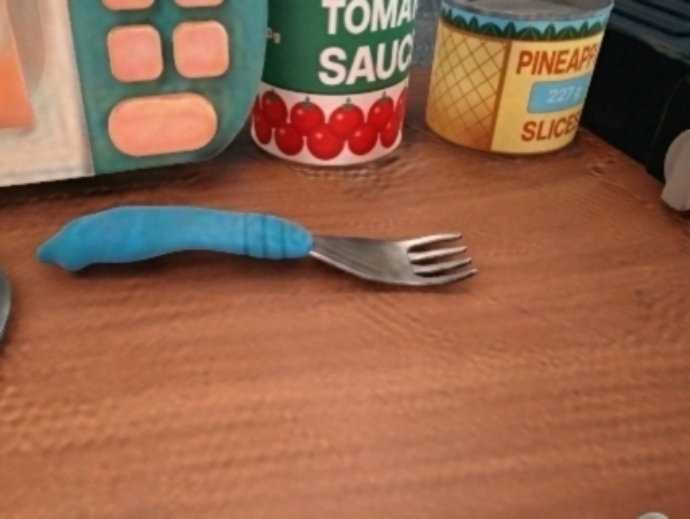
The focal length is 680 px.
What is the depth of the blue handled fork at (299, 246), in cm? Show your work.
Actual span: about 12.3 cm
Opposite edges: (57, 234), (459, 254)
Apparent span = sqrt((459 - 57)^2 + (254 - 234)^2) = 402 px
Depth = focal length * actual span / apparent span = 680 * 12.3 / 402 = 20.8 cm
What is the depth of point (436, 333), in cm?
18.9
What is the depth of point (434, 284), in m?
0.203
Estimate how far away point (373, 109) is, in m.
0.263
